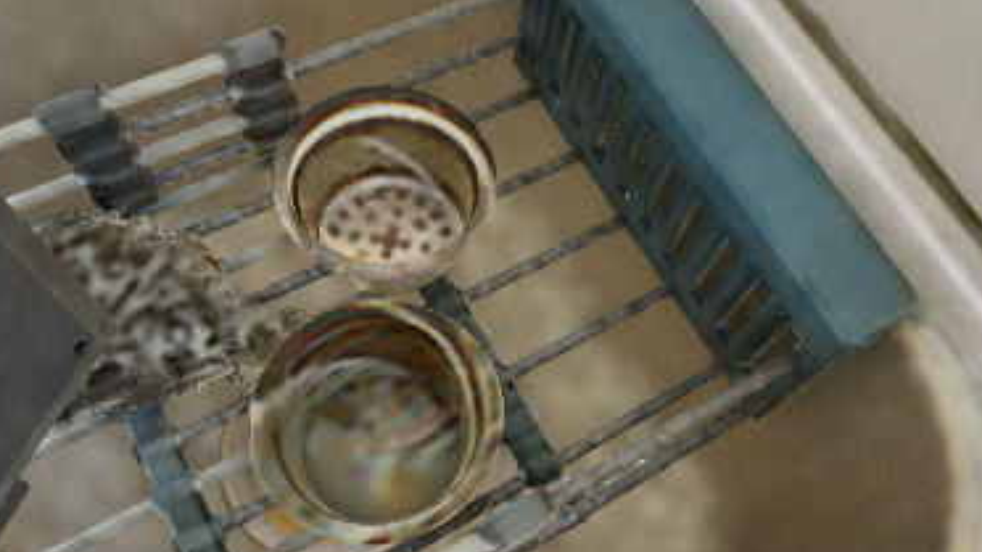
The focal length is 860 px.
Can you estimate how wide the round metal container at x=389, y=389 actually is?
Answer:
7.8 cm
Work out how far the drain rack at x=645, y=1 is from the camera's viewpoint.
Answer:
30.9 cm
